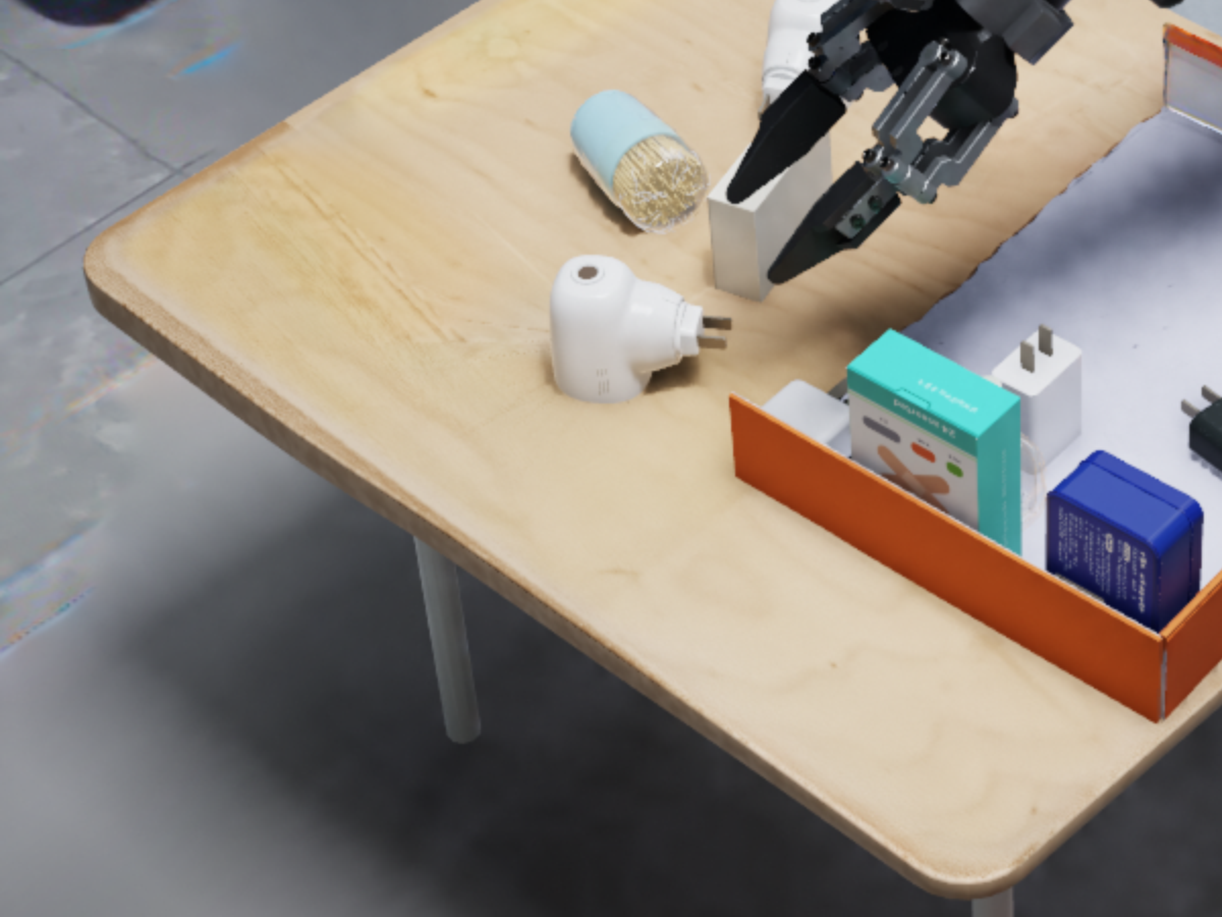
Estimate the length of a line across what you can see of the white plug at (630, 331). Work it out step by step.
Actual size ≈ 6.0 cm
Edge pixels: (593, 403), (656, 283)
Size in pixels = √((656 − 593)² + (403 − 283)²) = 136 px
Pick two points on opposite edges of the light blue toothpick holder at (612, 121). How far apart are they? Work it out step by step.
Actual size ≈ 3.8 cm
Edge pixels: (576, 156), (638, 100)
Size in pixels = √((638 − 576)² + (156 − 100)²) = 84 px
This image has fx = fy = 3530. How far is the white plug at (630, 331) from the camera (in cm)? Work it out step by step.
Depth = focal length × actual size ÷ size in pixels = 3530 × 6.0 ÷ 136 = 155.7 cm
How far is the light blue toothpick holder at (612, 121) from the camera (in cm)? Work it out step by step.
Depth = focal length × actual size ÷ size in pixels = 3530 × 3.8 ÷ 84 = 159.7 cm
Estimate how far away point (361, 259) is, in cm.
159.2
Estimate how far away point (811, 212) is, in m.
1.366
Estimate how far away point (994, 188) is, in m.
1.608
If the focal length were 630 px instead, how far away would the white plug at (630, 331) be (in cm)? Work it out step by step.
Depth = focal length × actual size ÷ size in pixels = 630 × 6.0 ÷ 136 = 27.8 cm
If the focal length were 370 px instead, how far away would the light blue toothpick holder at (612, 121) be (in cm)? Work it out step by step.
Depth = focal length × actual size ÷ size in pixels = 370 × 3.8 ÷ 84 = 16.7 cm
